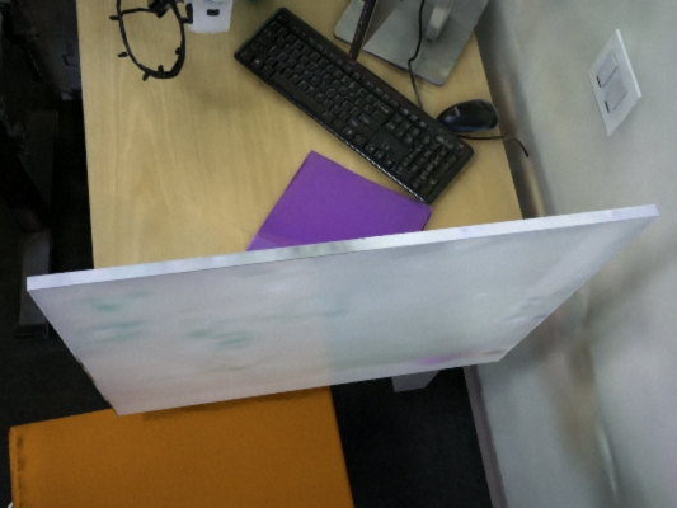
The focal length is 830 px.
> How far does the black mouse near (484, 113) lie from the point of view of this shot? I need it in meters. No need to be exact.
1.5
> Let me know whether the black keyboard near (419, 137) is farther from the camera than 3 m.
no
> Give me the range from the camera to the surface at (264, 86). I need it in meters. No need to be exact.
1.5
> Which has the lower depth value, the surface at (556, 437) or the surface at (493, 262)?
surface at (493, 262)
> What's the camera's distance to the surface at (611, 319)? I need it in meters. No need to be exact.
1.3
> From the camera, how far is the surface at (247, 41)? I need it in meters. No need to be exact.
1.5
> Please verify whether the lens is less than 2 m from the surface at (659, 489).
yes
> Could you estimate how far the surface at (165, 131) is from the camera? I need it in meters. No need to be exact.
1.4
